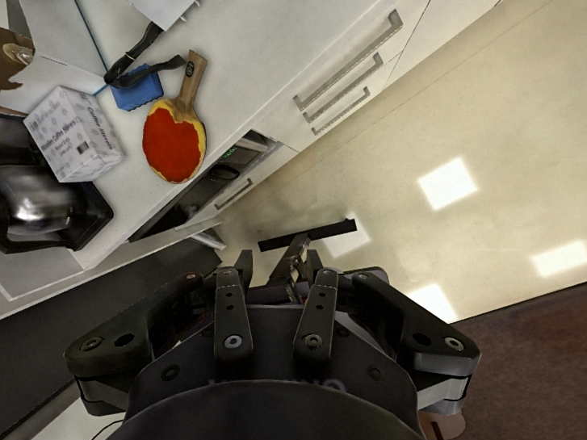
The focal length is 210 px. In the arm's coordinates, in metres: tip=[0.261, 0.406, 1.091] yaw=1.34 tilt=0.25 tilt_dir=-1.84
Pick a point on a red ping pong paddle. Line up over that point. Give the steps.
Red ping pong paddle: pixel (174, 136)
Spot straight below the gripper: (329, 184)
Offset right in the picture ≈ -0.296 m
Offset up in the picture ≈ 0.141 m
Picture right, in the arm's axes = (cos(yaw), sin(yaw)) = (cos(1.34), sin(1.34)) = (0.229, 0.973)
Picture up, in the arm's axes = (-sin(yaw), cos(yaw)) = (-0.973, 0.229)
Move = offset right * picture right + offset up * picture up = -0.296 * (0.229, 0.973) + 0.141 * (-0.973, 0.229) = (-0.205, -0.256) m
Goal = tip + move = (0.261, 0.406) + (-0.205, -0.256) = (0.056, 0.150) m
Length of the move = sqrt((-0.205)^2 + (-0.256)^2) = 0.328 m
Lined up already (within 0.02 m)? 0.328 >= 0.02, so no
